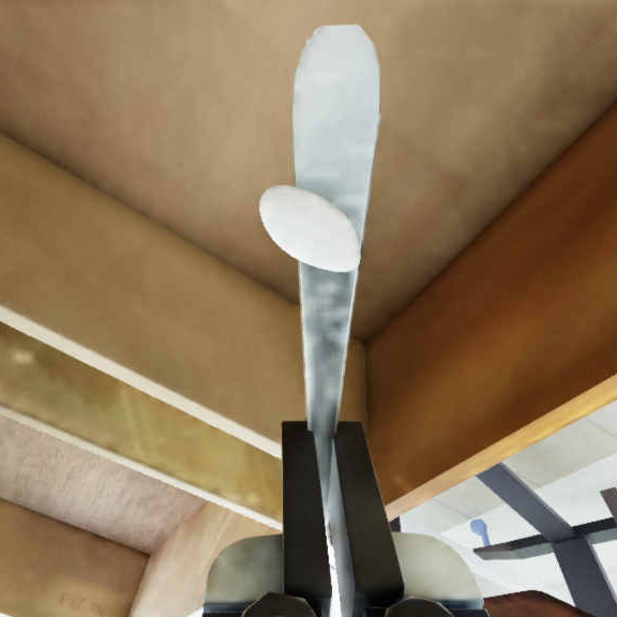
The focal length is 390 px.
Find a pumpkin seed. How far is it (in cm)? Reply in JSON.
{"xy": [311, 220], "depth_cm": 6.3}
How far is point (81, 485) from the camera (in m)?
0.53
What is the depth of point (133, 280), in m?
0.23
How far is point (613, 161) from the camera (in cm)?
17.7
